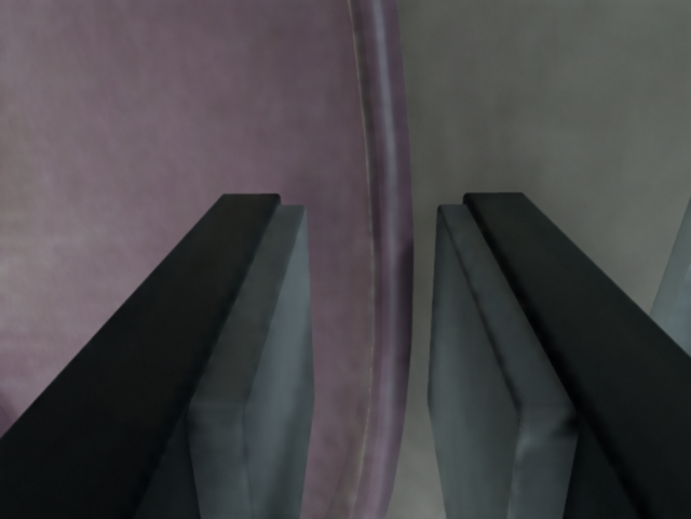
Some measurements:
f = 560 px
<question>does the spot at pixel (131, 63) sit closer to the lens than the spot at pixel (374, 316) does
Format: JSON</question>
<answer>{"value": false}</answer>
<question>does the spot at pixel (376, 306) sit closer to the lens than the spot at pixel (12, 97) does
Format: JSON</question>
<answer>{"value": true}</answer>
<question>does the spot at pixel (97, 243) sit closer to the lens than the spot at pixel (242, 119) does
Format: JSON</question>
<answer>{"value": false}</answer>
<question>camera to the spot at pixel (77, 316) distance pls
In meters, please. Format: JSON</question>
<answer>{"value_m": 0.174}</answer>
